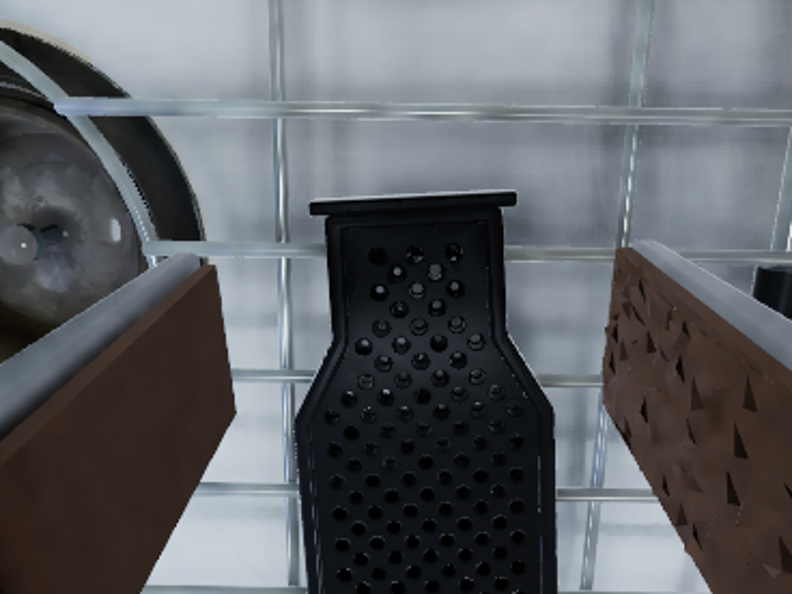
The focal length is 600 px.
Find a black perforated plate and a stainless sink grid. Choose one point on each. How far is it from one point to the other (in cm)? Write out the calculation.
Black perforated plate: at (476, 549), depth ≈ 12.4 cm
Stainless sink grid: at (775, 287), depth ≈ 12.1 cm
Offset in the image plane ≈ 8.1 cm
Depth offset = 12.4 - 12.1 = 0.3 cm
Total distance = √(offset in the image plane² + depth offset²) = √(8.1² + 0.3²) = 8.1 cm
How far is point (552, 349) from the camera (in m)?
0.149
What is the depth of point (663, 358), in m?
0.067
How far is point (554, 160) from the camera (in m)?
0.137
